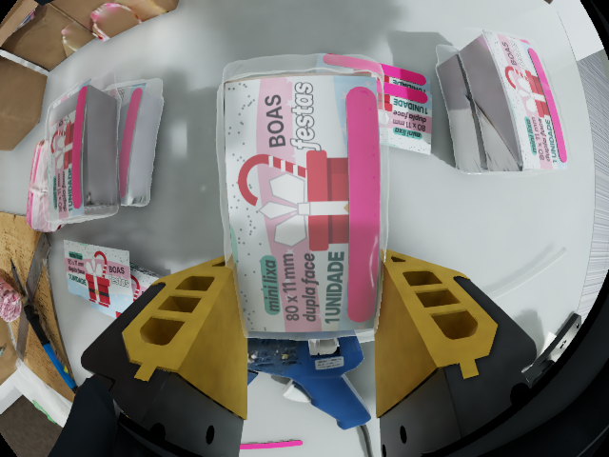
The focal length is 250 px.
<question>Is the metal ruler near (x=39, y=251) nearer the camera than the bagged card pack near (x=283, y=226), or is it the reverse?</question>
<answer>bagged card pack</answer>
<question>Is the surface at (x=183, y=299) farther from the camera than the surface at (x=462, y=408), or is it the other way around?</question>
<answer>surface at (x=183, y=299)</answer>
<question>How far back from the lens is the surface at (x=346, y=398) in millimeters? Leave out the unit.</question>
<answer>162</answer>
